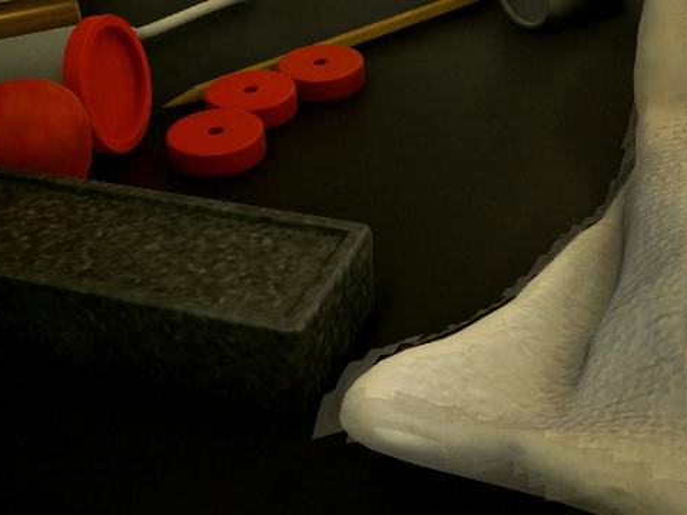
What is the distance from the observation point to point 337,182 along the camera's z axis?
14.23 inches

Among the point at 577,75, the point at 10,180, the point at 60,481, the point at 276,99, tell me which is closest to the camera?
the point at 60,481

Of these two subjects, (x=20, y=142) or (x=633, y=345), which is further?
(x=20, y=142)

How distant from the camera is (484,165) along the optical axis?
14.39 inches

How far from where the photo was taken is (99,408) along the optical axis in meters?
0.271

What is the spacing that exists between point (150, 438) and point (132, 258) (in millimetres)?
48

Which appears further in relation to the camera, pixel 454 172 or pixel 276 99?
pixel 276 99

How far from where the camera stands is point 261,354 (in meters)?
0.253

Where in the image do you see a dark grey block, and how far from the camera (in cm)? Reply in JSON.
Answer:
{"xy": [206, 272], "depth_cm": 27.1}

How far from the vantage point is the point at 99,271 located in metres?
0.275

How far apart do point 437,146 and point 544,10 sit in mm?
112

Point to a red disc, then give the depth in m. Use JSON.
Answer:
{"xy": [201, 146], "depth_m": 0.367}

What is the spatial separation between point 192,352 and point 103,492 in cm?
3.9

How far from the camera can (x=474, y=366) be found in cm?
23.6

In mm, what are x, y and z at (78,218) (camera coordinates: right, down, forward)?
(-74, -11, 298)

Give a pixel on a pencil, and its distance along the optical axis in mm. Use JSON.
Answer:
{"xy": [432, 13], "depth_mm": 475}

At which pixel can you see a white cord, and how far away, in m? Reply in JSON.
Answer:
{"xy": [205, 9], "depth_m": 0.486}

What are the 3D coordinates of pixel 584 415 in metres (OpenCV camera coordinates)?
(0.049, 0.032, 0.216)

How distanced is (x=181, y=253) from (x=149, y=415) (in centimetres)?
4.3

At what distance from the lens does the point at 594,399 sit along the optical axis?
220 mm

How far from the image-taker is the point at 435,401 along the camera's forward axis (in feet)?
0.728
